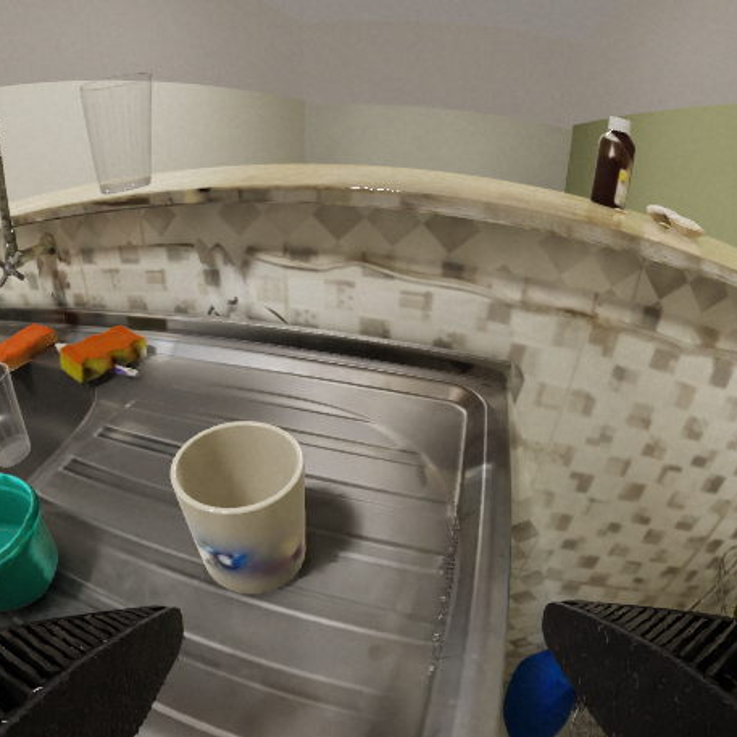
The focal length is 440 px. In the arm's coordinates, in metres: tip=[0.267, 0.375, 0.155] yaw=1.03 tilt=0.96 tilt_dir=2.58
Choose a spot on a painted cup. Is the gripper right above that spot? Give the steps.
Painted cup: at (260, 470)
Where the gripper would land: (348, 719)
Gap right in the image ≈ -0.059 m
Gap up in the image ≈ 0.150 m
Image right, in the arm's axes = (cos(yaw), sin(yaw)) = (cos(1.03), sin(1.03)) = (0.515, 0.857)
Image up, in the arm's axes = (-sin(yaw), cos(yaw)) = (-0.857, 0.515)
Move = gap right × image right + gap up × image up = -0.059 × (0.515, 0.857) + 0.150 × (-0.857, 0.515) = (-0.159, 0.027) m
Goal = tip + move = (0.267, 0.375) + (-0.159, 0.027) = (0.108, 0.402) m
Distance to move = √((-0.159)² + 0.027²) = 0.161 m
Lined up (within 0.02 m)? 0.161 ≥ 0.02, so no
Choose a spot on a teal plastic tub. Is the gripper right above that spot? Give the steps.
Teal plastic tub: at (0, 568)
Where the gripper would land: (348, 719)
Gap right in the image ≈ -0.215 m
Gap up in the image ≈ 0.046 m
Image right, in the arm's axes = (cos(yaw), sin(yaw)) = (cos(1.03), sin(1.03)) = (0.515, 0.857)
Image up, in the arm's axes = (-sin(yaw), cos(yaw)) = (-0.857, 0.515)
Move = gap right × image right + gap up × image up = -0.215 × (0.515, 0.857) + 0.046 × (-0.857, 0.515) = (-0.150, -0.161) m
Goal = tip + move = (0.267, 0.375) + (-0.150, -0.161) = (0.117, 0.214) m
Distance to move = √((-0.150)² + (-0.161)²) = 0.220 m
Lined up (within 0.02 m)? 0.220 ≥ 0.02, so no
